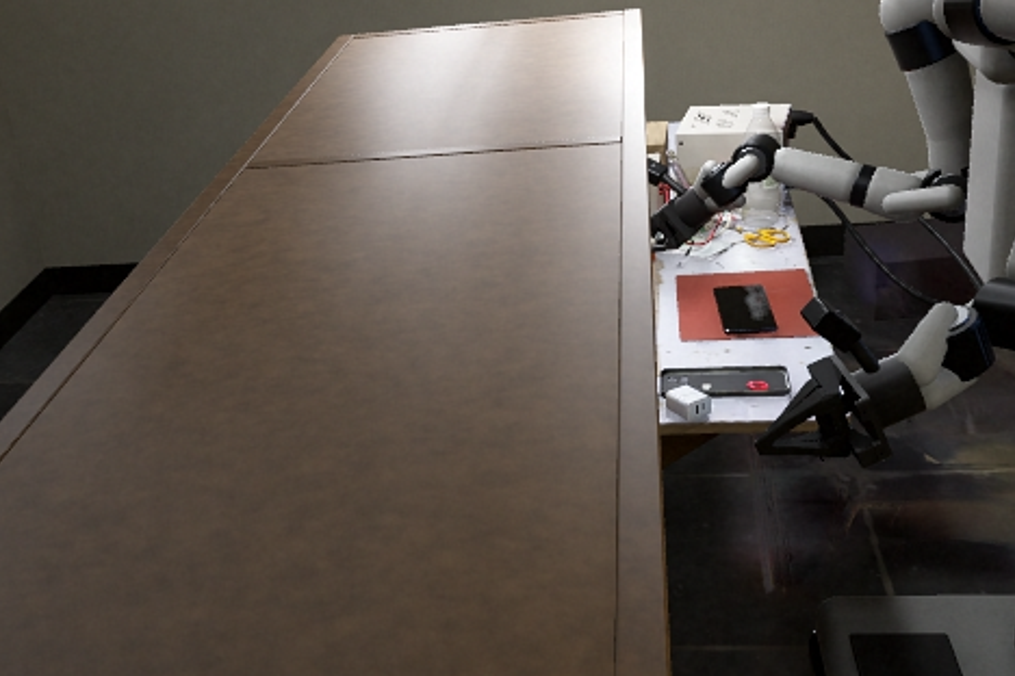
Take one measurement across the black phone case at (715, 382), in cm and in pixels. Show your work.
Actual span ≈ 17.5 cm
Endpoints: (659, 384), (789, 380)
Span in pixels = √((789 − 659)² + (384 − 380)²) = 130 px
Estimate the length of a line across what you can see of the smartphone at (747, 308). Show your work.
Actual span ≈ 8.0 cm
Endpoints: (718, 311), (771, 307)
Span in pixels = √((771 − 718)² + (311 − 307)²) = 53 px
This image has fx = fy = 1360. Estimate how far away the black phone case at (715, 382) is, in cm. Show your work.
Distance = focal length × actual span / span in pixels = 1360 × 17.5 / 130 = 183.1 cm
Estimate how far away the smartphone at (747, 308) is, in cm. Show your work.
Distance = focal length × actual span / span in pixels = 1360 × 8.0 / 53 = 205.3 cm
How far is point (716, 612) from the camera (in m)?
2.626
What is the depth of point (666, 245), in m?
2.172
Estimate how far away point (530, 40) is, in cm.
209.7
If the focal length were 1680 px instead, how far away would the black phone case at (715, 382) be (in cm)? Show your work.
Distance = focal length × actual span / span in pixels = 1680 × 17.5 / 130 = 226.2 cm
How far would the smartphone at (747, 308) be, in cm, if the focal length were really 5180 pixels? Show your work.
Distance = focal length × actual span / span in pixels = 5180 × 8.0 / 53 = 781.9 cm
